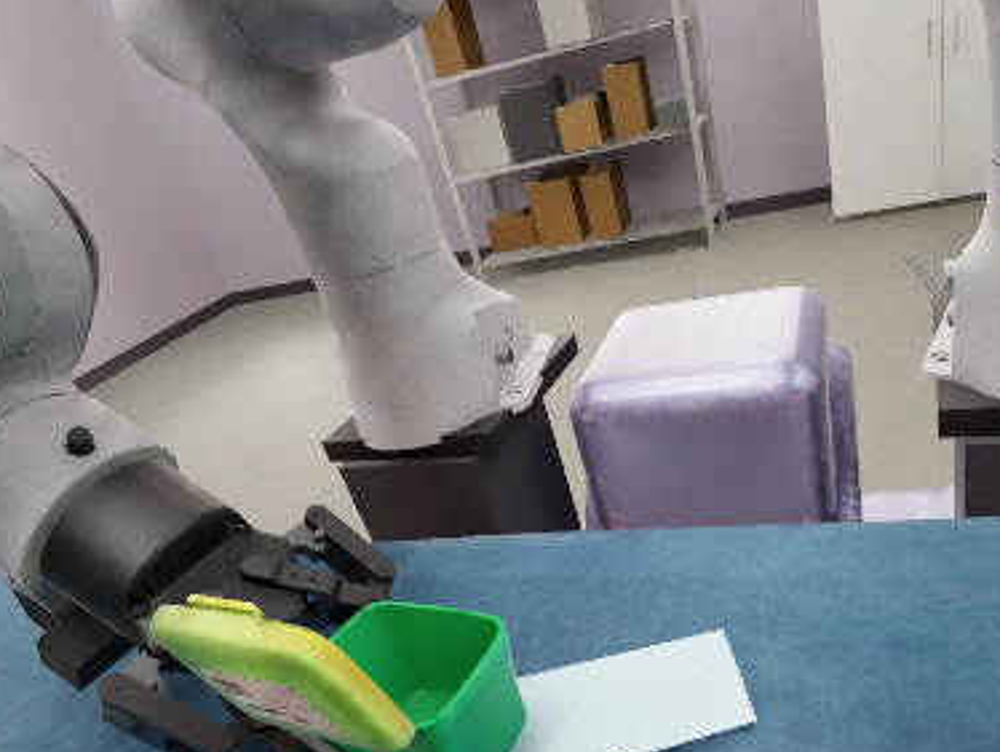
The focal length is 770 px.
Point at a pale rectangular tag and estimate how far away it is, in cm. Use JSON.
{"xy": [672, 686], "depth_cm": 36.7}
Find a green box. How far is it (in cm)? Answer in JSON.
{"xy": [418, 691], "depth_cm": 39.7}
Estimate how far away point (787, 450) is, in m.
0.598
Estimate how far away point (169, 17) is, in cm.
51.3
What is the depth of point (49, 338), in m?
0.352
